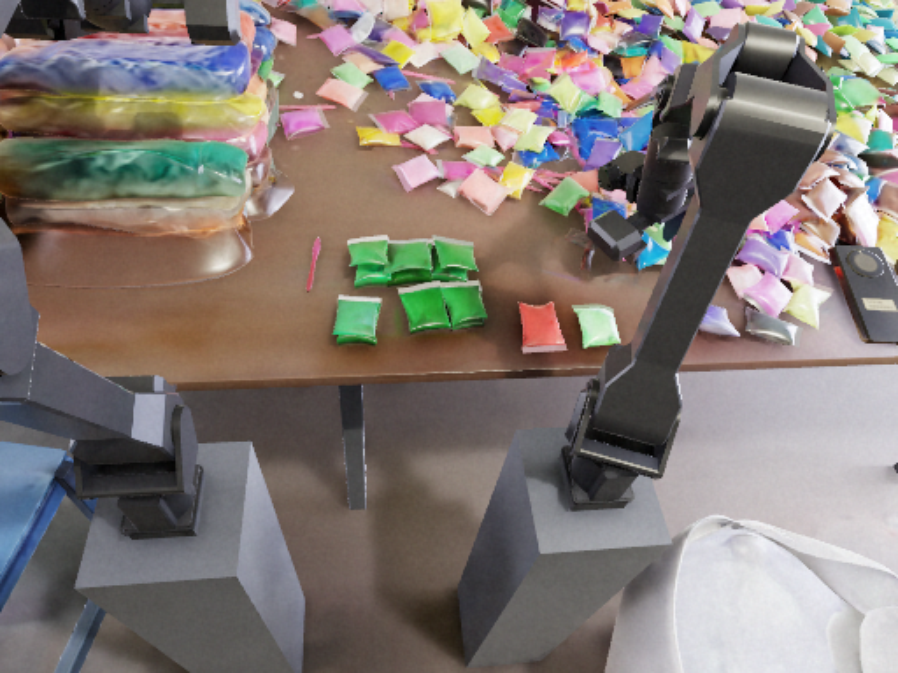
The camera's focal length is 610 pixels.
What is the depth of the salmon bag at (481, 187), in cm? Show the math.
Physical span ≈ 6.6 cm
Opposite edges: (468, 177), (501, 203)
Span in the image = √((501 − 468)² + (203 − 177)²) = 42 px
Depth = focal length × physical span ÷ span in the image = 610 × 6.6 ÷ 42 = 95.9 cm
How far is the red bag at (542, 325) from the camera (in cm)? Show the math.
Physical span ≈ 4.8 cm
Opposite edges: (522, 327), (558, 324)
Span in the image = √((558 − 522)² + (327 − 324)²) = 36 px
Depth = focal length × physical span ÷ span in the image = 610 × 4.8 ÷ 36 = 81.3 cm
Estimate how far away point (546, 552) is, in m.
0.603
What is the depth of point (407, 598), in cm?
116.2
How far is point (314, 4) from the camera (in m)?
1.200
